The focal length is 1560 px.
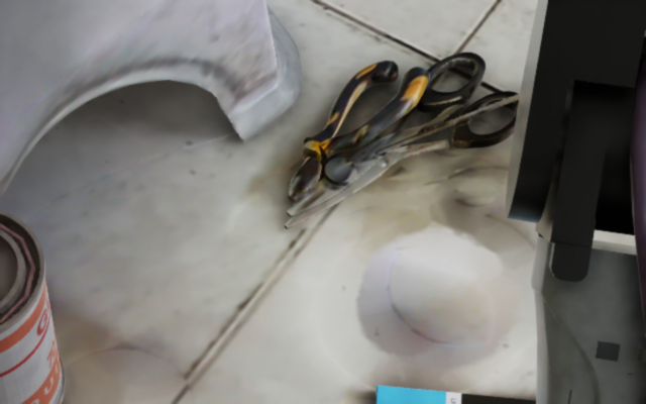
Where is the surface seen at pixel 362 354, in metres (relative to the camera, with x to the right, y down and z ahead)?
(0.020, 0.075, 0.765)

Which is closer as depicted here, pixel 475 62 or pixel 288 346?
pixel 288 346

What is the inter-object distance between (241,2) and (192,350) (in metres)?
0.17

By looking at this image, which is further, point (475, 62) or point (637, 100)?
point (475, 62)

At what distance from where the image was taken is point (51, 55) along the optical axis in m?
0.71

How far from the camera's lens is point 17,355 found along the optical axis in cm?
67.2

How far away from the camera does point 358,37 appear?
0.89 m

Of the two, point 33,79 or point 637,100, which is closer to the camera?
point 637,100

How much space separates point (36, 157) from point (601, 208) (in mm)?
431

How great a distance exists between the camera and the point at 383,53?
0.88m

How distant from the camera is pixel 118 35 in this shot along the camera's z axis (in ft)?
2.40

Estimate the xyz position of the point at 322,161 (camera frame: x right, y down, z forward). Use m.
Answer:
(0.000, -0.022, 0.836)

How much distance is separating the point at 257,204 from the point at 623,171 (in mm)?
377

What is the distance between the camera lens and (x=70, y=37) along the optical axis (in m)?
0.71

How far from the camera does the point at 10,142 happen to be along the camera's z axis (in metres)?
0.73

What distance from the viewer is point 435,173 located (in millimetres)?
834

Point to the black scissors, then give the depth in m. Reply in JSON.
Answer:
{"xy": [357, 170], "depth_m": 0.827}

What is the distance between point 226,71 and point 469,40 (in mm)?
164

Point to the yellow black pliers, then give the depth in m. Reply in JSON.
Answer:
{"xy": [316, 148], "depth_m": 0.824}
